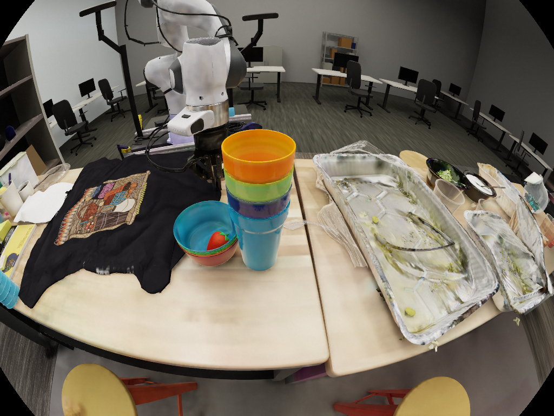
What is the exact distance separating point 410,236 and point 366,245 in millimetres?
198

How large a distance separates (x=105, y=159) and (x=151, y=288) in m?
0.642

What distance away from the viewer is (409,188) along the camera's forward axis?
0.573 meters

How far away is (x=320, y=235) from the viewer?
0.456 meters

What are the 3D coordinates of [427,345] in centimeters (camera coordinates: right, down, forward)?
(26.6, 24.3, 26.9)

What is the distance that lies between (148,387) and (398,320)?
0.874m

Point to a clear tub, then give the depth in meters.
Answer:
[444, 192], 0.529 meters

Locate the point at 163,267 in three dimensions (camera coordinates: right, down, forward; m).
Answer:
(-0.212, 0.111, 0.364)

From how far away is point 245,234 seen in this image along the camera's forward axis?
30.7 centimetres

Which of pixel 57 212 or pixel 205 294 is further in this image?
pixel 57 212

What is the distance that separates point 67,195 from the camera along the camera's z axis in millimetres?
481

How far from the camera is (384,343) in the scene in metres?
0.285

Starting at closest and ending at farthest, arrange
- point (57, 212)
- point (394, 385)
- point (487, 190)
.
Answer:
point (57, 212)
point (487, 190)
point (394, 385)

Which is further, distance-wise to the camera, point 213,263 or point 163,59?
point 163,59

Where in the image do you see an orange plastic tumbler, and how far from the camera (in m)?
(277,157), 0.297 m

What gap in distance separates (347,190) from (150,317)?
539 mm

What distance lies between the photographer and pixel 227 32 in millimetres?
398

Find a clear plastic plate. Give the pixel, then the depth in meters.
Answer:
(50,180), 0.551 meters

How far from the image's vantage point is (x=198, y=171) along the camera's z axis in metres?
0.480

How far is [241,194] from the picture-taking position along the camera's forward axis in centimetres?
25.2
